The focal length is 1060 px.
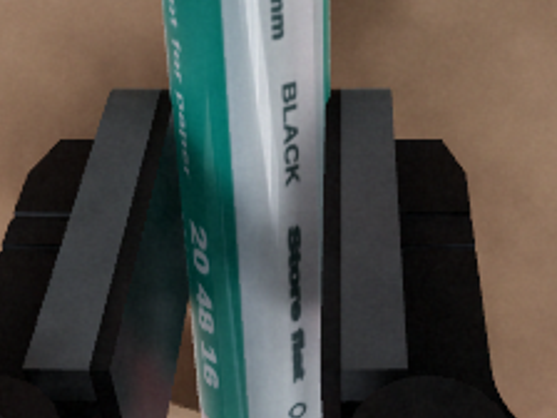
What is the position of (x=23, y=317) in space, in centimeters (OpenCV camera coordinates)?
(-2.1, 0.9, 9.1)

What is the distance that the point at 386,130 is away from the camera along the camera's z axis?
9.9 centimetres

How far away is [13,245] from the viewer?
97mm

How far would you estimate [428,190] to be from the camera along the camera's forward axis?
99 mm

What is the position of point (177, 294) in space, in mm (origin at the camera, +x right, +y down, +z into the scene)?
(-10, 9, 109)

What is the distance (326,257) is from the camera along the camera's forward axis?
3.48 inches

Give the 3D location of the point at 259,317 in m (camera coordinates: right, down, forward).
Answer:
(-0.002, 0.011, 0.110)

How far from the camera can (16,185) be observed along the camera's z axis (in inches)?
5.79

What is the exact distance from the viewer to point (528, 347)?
15.1 cm

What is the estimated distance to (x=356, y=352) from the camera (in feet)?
0.266

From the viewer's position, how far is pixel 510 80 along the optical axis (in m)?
0.129

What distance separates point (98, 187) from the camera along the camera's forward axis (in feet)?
0.315
